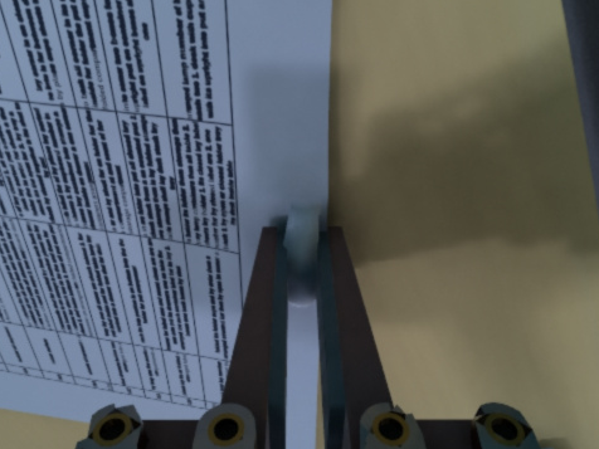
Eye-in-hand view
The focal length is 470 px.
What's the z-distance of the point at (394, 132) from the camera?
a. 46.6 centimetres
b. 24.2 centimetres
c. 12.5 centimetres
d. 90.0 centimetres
c. 12.5 centimetres
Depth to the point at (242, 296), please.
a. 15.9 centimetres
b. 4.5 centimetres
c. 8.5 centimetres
a. 15.9 centimetres
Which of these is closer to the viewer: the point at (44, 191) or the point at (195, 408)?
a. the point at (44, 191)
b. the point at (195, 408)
a. the point at (44, 191)
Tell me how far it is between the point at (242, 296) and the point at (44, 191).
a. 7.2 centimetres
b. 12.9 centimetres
a. 7.2 centimetres
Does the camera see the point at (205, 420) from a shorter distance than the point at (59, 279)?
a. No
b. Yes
b. Yes
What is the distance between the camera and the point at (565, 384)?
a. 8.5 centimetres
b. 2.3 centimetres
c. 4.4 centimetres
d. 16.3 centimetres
d. 16.3 centimetres
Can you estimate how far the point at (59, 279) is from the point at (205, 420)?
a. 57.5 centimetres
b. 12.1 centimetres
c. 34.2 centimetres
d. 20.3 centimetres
b. 12.1 centimetres
